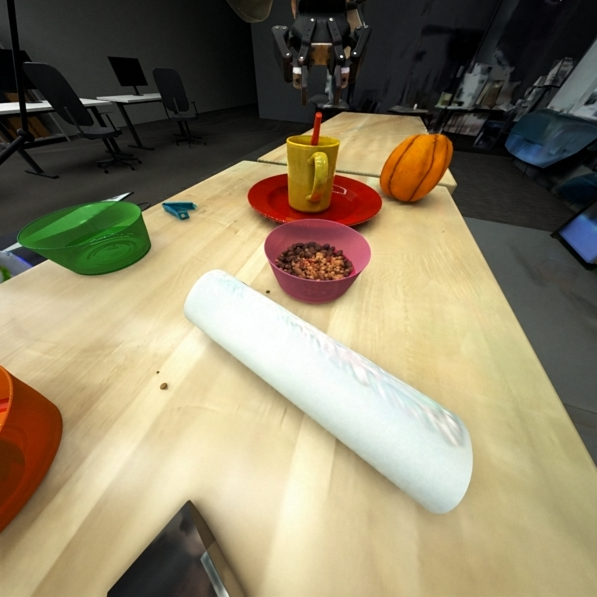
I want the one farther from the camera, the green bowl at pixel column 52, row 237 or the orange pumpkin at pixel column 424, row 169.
The orange pumpkin lies farther out.
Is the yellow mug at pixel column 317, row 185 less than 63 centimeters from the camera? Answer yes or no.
yes
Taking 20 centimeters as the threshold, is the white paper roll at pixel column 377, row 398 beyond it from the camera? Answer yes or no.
no
